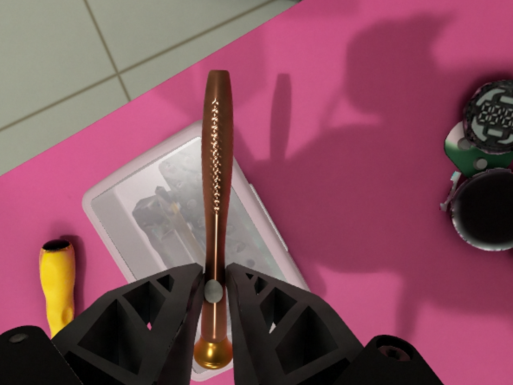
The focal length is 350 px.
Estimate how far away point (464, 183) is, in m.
0.171
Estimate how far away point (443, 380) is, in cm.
19.3
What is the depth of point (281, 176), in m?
0.184
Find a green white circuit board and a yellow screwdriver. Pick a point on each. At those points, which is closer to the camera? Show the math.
Green white circuit board: at (476, 161), depth ≈ 17.0 cm
Yellow screwdriver: at (55, 292), depth ≈ 19.1 cm
Depths: 17.0 < 19.1
Closer: green white circuit board
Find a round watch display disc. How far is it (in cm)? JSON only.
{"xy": [498, 108], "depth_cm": 16.2}
